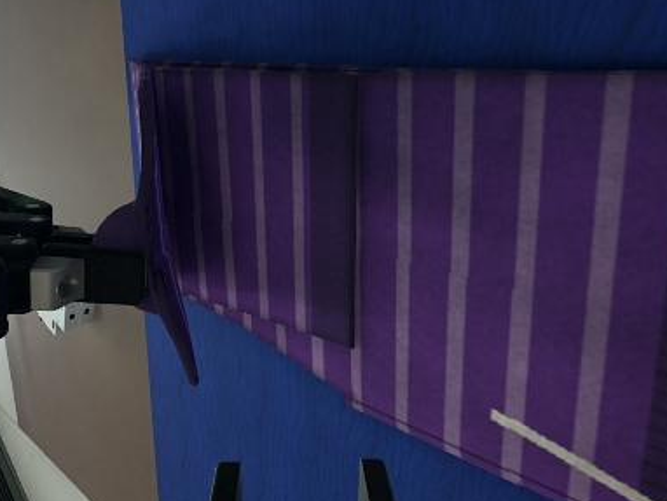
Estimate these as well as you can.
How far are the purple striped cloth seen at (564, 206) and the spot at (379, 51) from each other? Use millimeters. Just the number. 98
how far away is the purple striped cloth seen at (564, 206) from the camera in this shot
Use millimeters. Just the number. 221
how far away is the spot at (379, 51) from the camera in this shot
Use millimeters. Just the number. 263
